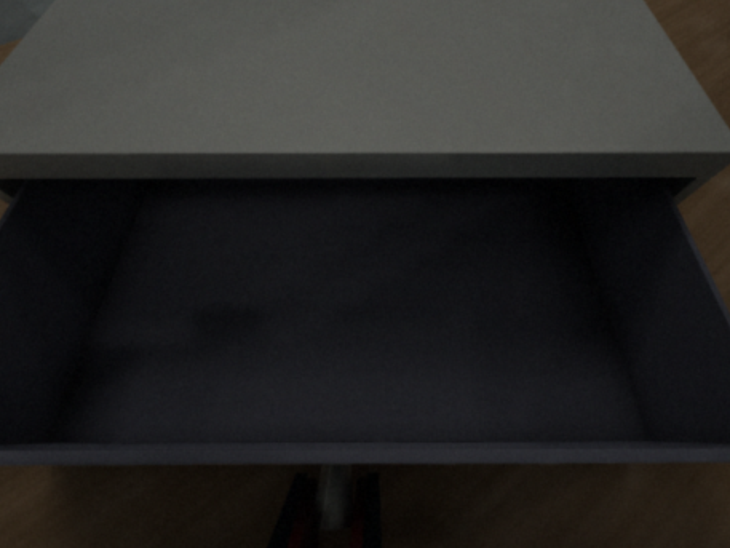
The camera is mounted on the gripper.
Operator: Between the desktop storage box at (398, 275) and point (510, 483), how far is it?
1) 42.5 centimetres
2) 9.2 centimetres
3) 19.8 centimetres
4) 4.3 centimetres
Robot: 2)
Operator: Between point (281, 166) and point (464, 424), how far is it?
1) 11.6 centimetres
2) 39.6 centimetres
3) 21.4 centimetres
4) 6.3 centimetres
Robot: 1)
Operator: Between point (11, 320) and point (607, 353), how far is it?
1) 35.1 centimetres
2) 22.5 centimetres
3) 14.4 centimetres
Robot: 2)
Operator: Between point (444, 310) and point (599, 31), how far is it?
1) 7.4 centimetres
2) 4.3 centimetres
3) 12.7 centimetres
Robot: 3)
Operator: What is the distance between the camera and the desktop storage box at (398, 275)?
1) 11.5 centimetres
2) 16.4 centimetres
3) 8.0 centimetres
Robot: 2)
